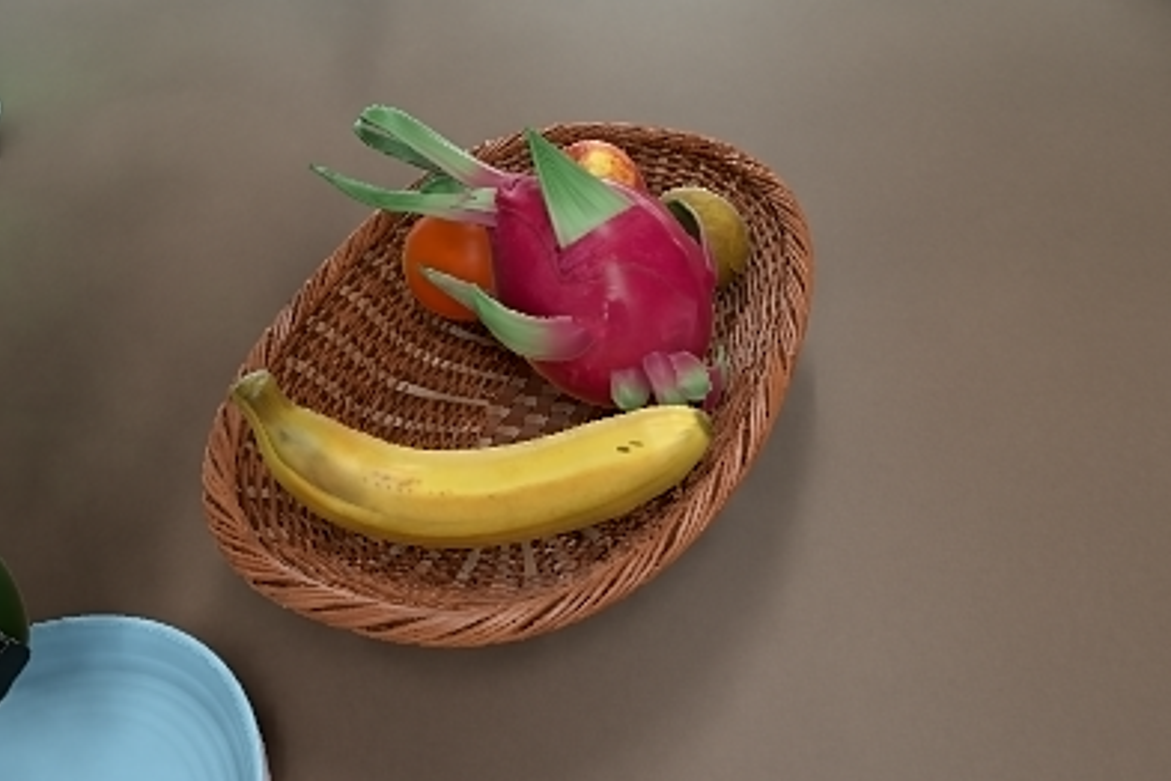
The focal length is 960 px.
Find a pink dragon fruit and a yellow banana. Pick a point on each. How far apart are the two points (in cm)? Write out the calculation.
Pink dragon fruit: at (636, 278), depth ≈ 42.0 cm
Yellow banana: at (376, 484), depth ≈ 40.3 cm
Difference across the image ≈ 13.9 cm
Depth difference = 42.0 - 40.3 = 1.7 cm
Distance = √(difference across the image² + depth difference²) = √(13.9² + 1.7²) = 14.0 cm
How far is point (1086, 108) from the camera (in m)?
0.69
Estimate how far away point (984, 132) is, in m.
0.67
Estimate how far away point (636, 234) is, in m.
0.43
